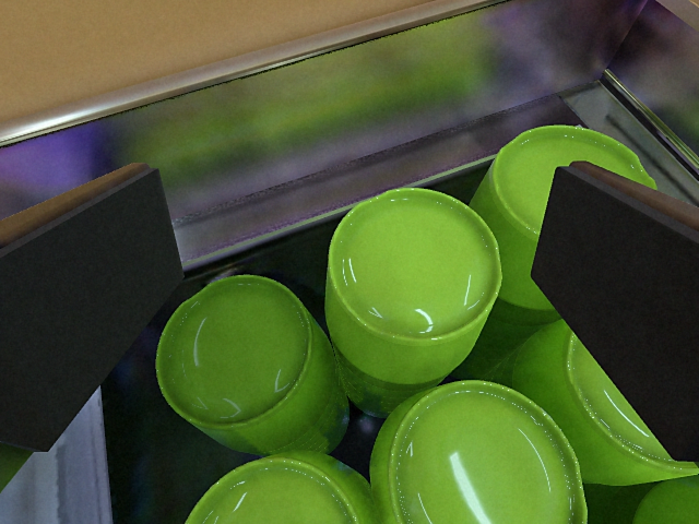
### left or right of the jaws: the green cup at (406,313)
right

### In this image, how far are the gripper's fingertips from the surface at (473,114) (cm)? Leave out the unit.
24.2

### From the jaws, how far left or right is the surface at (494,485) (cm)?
6.7 to the right

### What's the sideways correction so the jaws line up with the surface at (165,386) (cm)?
10.8 to the left

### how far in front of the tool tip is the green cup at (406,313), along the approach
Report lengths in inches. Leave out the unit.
3.1

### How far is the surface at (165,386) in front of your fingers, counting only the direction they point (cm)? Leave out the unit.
7.5

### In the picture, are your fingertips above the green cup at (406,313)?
yes

